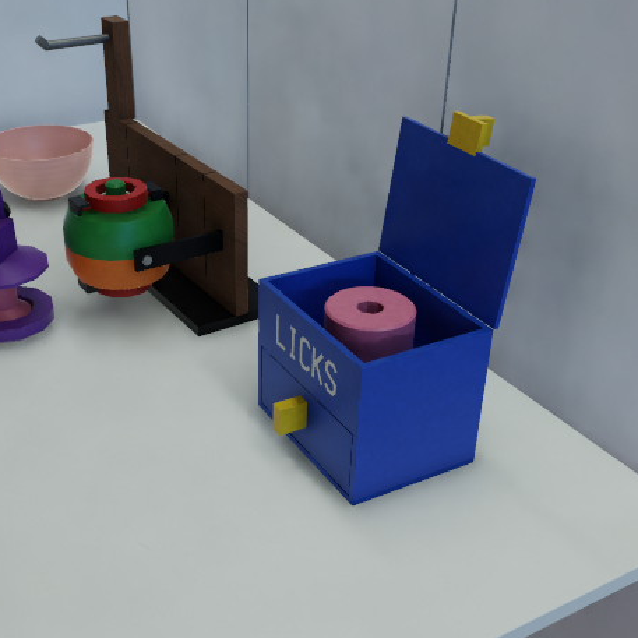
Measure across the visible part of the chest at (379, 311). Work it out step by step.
Physical span ≈ 31.6 cm
Opposite edges: (339, 491), (421, 123)
Span in pixels = √((421 − 339)² + (491 − 123)²) = 377 px
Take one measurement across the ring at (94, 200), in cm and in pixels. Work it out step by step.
Physical span ≈ 6.9 cm
Opposite edges: (84, 195), (150, 195)
Span in pixels = 150 − 84 = 66 px
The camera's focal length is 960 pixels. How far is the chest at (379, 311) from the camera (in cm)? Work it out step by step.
Distance = focal length × physical span / span in pixels = 960 × 31.6 / 377 = 80.5 cm
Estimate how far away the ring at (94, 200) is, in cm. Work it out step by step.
Distance = focal length × physical span / span in pixels = 960 × 6.9 / 66 = 100.4 cm
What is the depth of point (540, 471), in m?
0.82
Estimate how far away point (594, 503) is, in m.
0.79
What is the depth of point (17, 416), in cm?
88.2
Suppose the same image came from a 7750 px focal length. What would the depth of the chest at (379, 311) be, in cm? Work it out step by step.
Distance = focal length × physical span / span in pixels = 7750 × 31.6 / 377 = 649.6 cm
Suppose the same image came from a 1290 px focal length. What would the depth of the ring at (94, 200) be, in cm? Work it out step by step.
Distance = focal length × physical span / span in pixels = 1290 × 6.9 / 66 = 134.9 cm
